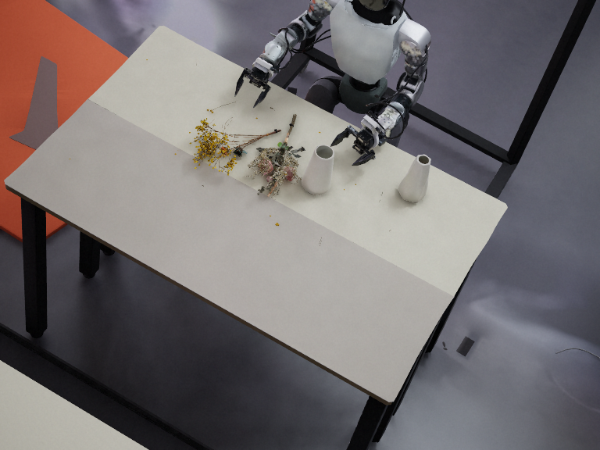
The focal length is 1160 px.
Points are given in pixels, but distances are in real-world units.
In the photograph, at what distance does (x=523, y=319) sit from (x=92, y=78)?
1.837 m

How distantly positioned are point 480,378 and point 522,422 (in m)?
0.198

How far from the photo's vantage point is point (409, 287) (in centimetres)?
308.9

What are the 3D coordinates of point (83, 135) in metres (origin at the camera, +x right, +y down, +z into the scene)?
(-0.602, -0.249, 3.227)

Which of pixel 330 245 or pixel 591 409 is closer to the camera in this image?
pixel 330 245

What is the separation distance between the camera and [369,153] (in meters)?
3.255

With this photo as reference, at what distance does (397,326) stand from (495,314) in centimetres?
113.7

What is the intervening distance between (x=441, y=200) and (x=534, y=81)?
171.8 centimetres

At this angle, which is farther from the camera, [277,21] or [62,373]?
[277,21]

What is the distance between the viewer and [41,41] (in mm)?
4469

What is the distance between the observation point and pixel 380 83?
359.4 cm

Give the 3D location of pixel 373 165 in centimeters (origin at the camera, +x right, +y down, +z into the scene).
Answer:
(21.3, -17.2, 333.7)

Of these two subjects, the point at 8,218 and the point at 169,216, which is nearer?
the point at 169,216

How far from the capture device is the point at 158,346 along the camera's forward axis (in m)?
3.754

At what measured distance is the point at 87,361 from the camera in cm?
367.8

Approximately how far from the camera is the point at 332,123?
11.190 feet

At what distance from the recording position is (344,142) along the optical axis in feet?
11.066
